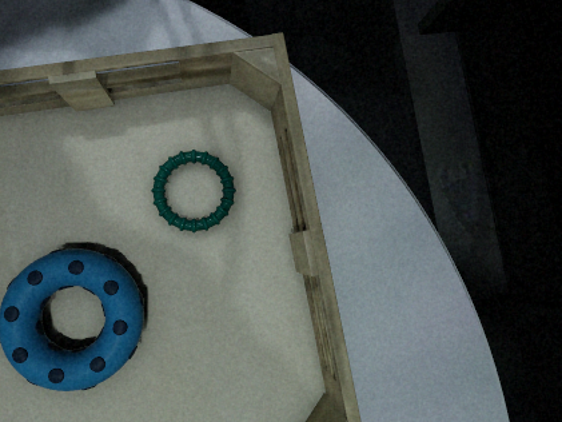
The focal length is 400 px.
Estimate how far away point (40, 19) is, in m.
0.314
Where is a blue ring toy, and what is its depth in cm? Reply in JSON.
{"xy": [32, 347], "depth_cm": 26.3}
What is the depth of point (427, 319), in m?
0.318
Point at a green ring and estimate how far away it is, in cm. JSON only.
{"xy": [180, 159], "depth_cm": 30.0}
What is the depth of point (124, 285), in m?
0.273
